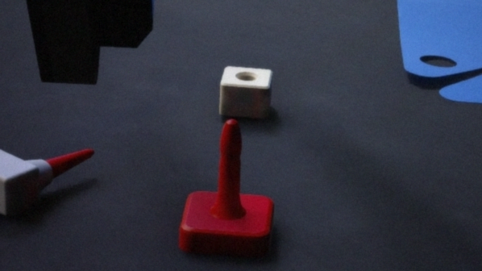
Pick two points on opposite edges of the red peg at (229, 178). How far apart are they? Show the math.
Real size ≈ 3.8 cm
Endpoints: (223, 256), (235, 120)
Size in pixels = √((235 − 223)² + (256 − 120)²) = 137 px
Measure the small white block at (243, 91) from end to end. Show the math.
Real size ≈ 1.8 cm
Endpoints: (220, 90), (271, 94)
Size in pixels = √((271 − 220)² + (94 − 90)²) = 51 px
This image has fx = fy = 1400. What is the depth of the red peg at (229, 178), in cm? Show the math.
Depth = focal length × real size ÷ size in pixels = 1400 × 3.8 ÷ 137 = 38.8 cm
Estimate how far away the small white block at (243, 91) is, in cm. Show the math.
Depth = focal length × real size ÷ size in pixels = 1400 × 1.8 ÷ 51 = 49.4 cm
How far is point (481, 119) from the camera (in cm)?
48.9
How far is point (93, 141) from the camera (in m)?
0.453
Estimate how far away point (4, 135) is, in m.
0.452
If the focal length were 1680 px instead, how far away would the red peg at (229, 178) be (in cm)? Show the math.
Depth = focal length × real size ÷ size in pixels = 1680 × 3.8 ÷ 137 = 46.6 cm
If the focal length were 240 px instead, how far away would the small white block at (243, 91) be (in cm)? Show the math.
Depth = focal length × real size ÷ size in pixels = 240 × 1.8 ÷ 51 = 8.5 cm
